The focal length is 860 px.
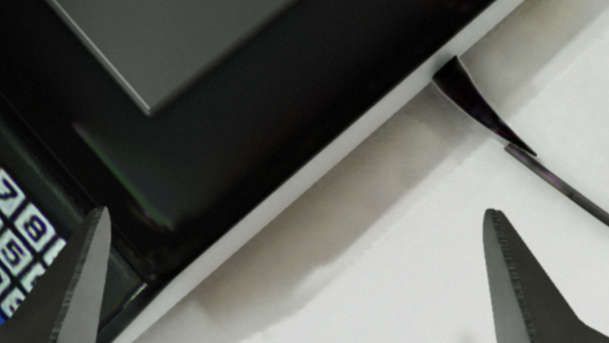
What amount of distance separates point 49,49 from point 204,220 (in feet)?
0.240

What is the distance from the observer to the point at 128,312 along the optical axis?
27.2 centimetres

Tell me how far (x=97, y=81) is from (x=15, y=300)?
0.079 metres

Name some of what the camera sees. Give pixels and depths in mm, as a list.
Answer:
- black power cord (459, 82): 351 mm

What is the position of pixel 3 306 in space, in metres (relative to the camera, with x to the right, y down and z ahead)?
(-0.102, 0.046, 0.292)

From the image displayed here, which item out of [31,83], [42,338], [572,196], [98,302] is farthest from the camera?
[572,196]

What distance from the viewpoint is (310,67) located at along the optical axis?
0.282 meters

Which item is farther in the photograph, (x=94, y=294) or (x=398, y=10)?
(x=398, y=10)

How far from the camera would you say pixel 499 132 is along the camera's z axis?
1.162 feet

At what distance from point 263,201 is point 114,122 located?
0.053 m

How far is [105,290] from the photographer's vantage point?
0.271 meters

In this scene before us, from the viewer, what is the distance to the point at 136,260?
0.264 m

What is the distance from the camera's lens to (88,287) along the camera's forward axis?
0.132 meters

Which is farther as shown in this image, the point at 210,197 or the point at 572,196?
the point at 572,196

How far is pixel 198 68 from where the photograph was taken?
274mm

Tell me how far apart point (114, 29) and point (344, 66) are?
75 mm

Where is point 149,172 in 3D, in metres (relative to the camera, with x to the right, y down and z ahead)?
(-0.048, 0.000, 0.269)

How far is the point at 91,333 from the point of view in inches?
5.28
